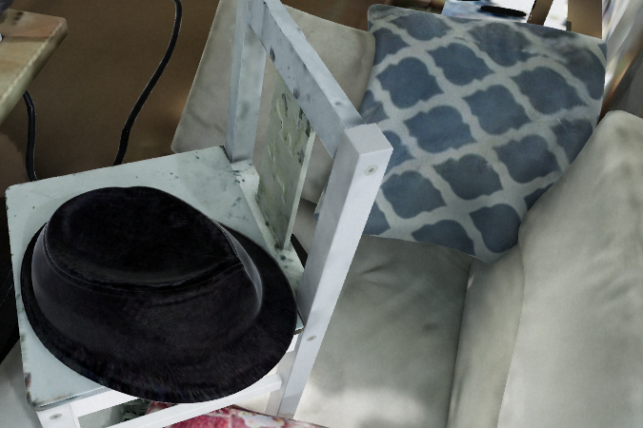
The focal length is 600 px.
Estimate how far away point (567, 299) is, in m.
0.692
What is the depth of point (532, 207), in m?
0.908
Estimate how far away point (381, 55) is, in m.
1.009
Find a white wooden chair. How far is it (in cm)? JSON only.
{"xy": [320, 110], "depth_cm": 48.6}
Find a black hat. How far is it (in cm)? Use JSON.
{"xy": [91, 266], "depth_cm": 51.5}
